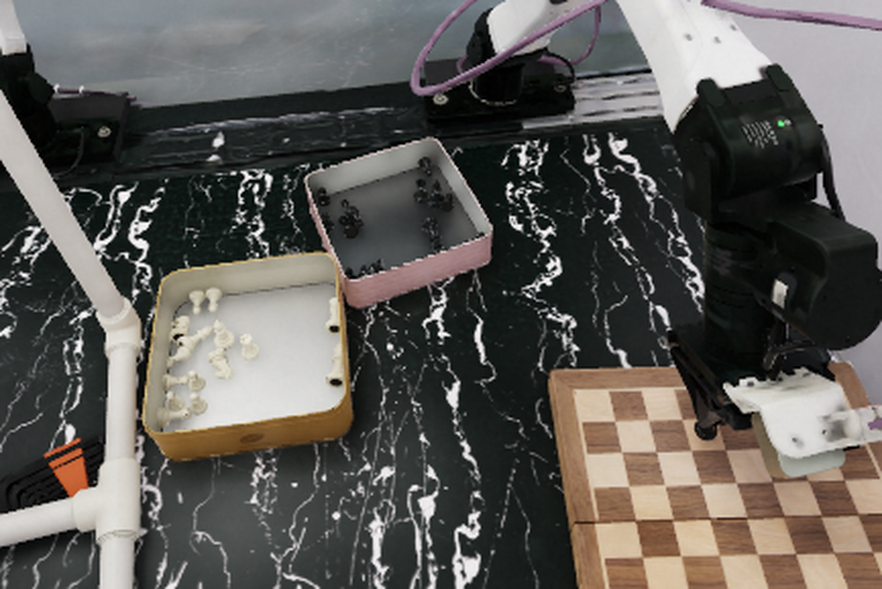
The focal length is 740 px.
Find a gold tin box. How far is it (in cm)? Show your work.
Position in the image: (292, 339)
Opposite edges: (149, 369), (348, 344)
Size in the image = sqrt((348 - 149)^2 + (369 - 344)^2) = 201 px
Physical size ≈ 19.4 cm
Distance = focal length * physical size / size in the image = 740 * 19.4 / 201 = 71.4 cm
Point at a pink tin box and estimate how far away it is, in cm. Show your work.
Position in the image: (383, 210)
Opposite edges: (324, 245), (472, 193)
Size in the image = sqrt((472 - 324)^2 + (245 - 193)^2) = 157 px
Physical size ≈ 18.3 cm
Distance = focal length * physical size / size in the image = 740 * 18.3 / 157 = 86.3 cm
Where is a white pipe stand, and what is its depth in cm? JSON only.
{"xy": [86, 514], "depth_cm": 62.3}
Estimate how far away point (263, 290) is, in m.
0.81
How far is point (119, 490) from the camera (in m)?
0.63
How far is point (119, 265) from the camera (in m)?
0.85
